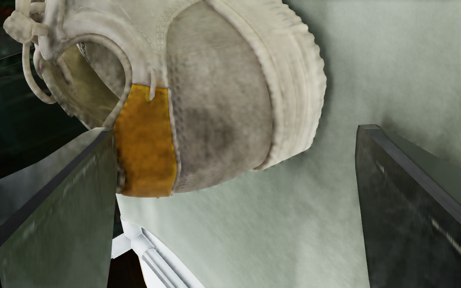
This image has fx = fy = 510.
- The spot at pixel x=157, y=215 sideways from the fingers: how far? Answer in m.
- Left: 0.055 meters.
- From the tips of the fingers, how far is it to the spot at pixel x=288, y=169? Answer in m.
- 0.080 meters.
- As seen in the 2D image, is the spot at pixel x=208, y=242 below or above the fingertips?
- Below.
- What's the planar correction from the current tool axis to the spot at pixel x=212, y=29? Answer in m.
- Left: 0.008 meters; up: 0.033 meters.
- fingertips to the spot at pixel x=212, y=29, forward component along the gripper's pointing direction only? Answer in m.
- 0.033 meters.
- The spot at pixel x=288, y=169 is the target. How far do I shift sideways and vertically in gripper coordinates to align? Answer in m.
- Right: 0.021 meters; down: 0.026 meters.
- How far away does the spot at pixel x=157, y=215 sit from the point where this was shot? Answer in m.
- 0.368 meters.
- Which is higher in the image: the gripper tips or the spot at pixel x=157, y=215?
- The gripper tips.
